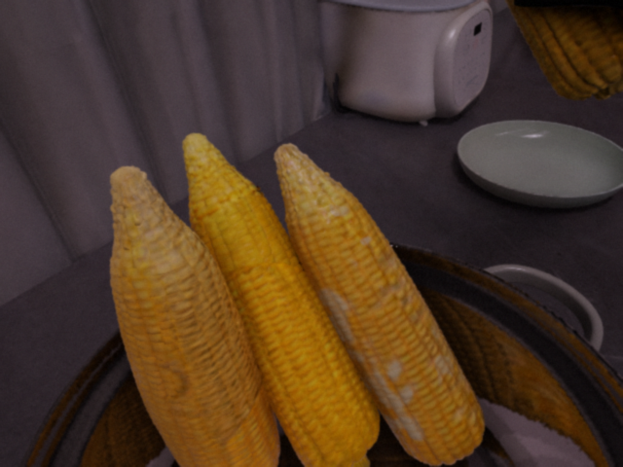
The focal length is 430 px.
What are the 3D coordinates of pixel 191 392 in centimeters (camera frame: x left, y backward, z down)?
(5.1, -18.1, 6.7)

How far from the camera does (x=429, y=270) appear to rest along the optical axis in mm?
246

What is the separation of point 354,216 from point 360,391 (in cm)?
9.0

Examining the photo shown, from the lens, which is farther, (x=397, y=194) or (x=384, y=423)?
(x=397, y=194)

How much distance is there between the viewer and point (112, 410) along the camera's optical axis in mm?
196

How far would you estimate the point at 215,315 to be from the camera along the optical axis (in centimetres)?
17.5

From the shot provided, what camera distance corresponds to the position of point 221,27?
1.729 feet

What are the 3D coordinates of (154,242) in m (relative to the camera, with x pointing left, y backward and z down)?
(0.057, -0.156, 0.003)

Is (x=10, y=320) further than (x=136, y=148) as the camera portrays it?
No

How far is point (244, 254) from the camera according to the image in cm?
20.1

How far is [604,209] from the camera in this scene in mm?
487

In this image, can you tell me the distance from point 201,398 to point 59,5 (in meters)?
0.387

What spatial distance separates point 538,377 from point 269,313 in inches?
5.08

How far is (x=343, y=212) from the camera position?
0.204 m

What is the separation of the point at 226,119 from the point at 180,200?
12.8 cm

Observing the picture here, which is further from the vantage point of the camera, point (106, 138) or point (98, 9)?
point (106, 138)

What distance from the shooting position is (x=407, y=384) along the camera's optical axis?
8.27 inches

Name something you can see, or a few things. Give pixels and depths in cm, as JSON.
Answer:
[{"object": "light green plate", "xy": [514, 159], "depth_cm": 58.0}, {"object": "yellow corn", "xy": [149, 285], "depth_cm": 15.8}]
